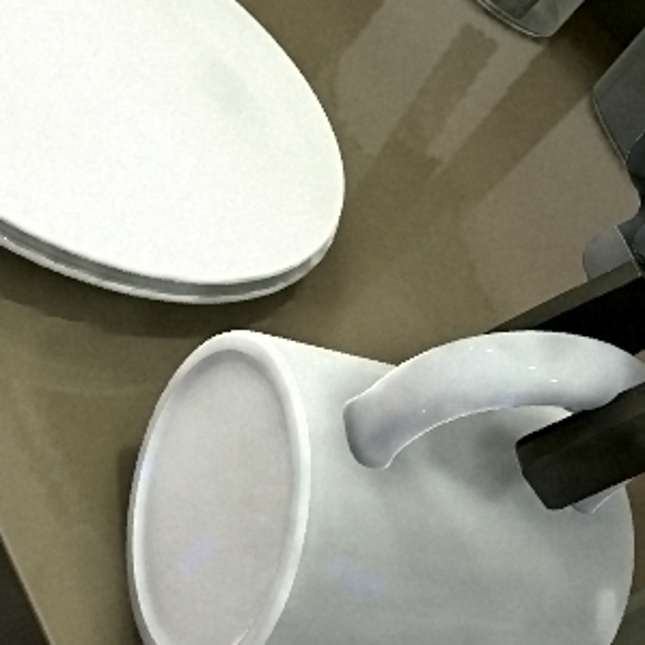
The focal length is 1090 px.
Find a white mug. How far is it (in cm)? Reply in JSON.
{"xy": [309, 583], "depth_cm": 21.7}
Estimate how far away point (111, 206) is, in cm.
33.9
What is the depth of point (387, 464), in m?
0.227
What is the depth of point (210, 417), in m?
0.259
